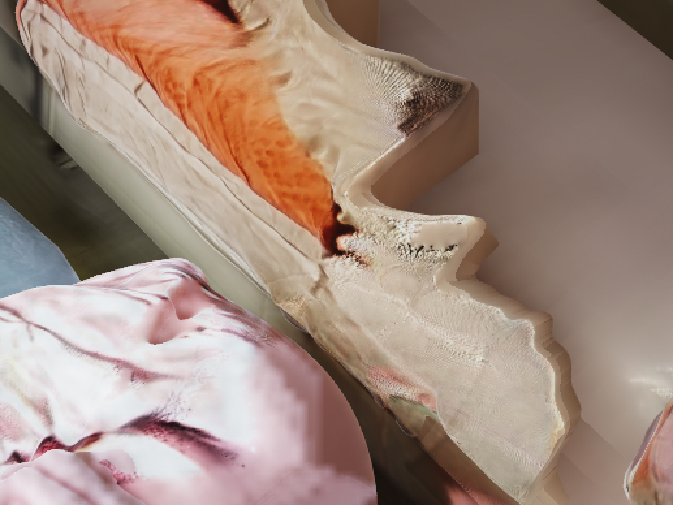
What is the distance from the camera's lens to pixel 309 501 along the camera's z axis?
0.923 metres

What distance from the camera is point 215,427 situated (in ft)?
2.951

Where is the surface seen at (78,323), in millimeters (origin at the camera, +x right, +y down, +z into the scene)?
(-298, 84, 1019)

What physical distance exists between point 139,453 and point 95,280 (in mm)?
452

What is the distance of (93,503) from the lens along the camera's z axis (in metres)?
0.767

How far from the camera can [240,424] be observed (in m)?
0.909

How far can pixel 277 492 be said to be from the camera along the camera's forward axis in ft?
2.907

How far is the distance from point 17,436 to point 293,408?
0.295m

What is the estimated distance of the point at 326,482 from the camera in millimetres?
936

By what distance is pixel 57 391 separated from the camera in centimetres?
96.6

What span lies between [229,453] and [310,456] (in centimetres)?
9.4

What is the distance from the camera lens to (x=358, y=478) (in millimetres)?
990

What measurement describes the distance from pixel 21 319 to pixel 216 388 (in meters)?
0.283

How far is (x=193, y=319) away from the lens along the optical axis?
1052 mm

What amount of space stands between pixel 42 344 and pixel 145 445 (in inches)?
8.75

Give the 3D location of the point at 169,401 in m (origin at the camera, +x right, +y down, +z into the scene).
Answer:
(-0.176, 0.160, 0.913)

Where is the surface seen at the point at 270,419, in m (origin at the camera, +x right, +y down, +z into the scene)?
(-0.073, 0.184, 0.925)

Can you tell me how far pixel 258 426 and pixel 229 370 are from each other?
0.246 ft
